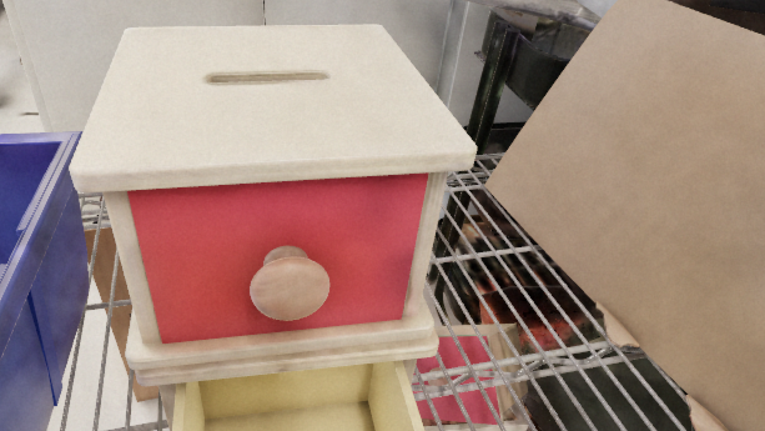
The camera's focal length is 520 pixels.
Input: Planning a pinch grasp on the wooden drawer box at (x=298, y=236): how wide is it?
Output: 140 mm
